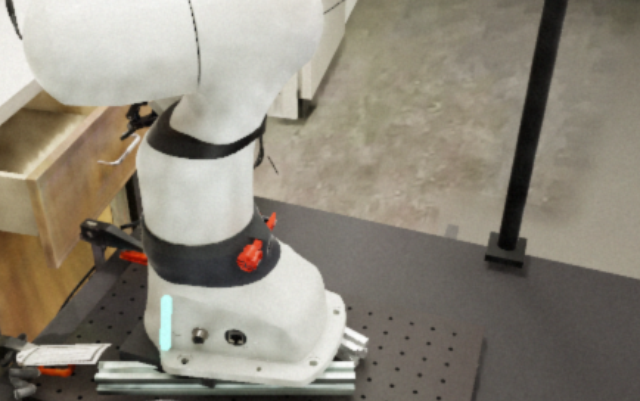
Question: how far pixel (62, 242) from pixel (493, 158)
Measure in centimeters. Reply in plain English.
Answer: I get 193.3 cm.

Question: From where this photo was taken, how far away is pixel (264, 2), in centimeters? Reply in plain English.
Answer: It's 59.6 cm away.

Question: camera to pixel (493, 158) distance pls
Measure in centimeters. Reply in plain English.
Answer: 275.8 cm or so.

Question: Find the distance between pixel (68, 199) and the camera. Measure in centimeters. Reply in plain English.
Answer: I'd estimate 116.4 cm.

